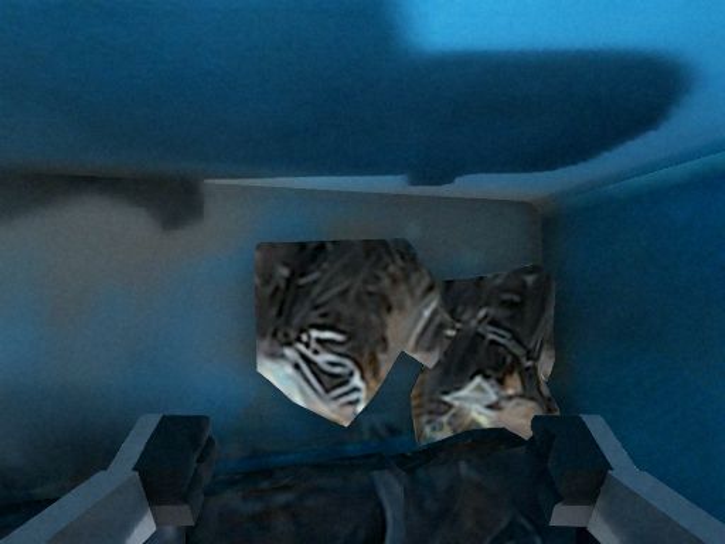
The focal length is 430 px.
> To get the tool pointing straight at the spot at pixel column 106, row 143, which way do I go and by how much?
Left by 71mm; up by 61mm.
> Is the plastic packet @ column 364, row 320 less than 20mm away from the gripper tips or not?
No.
> Is it a move to the right to line the TCP up with the spot at pixel column 677, row 346?
Yes.
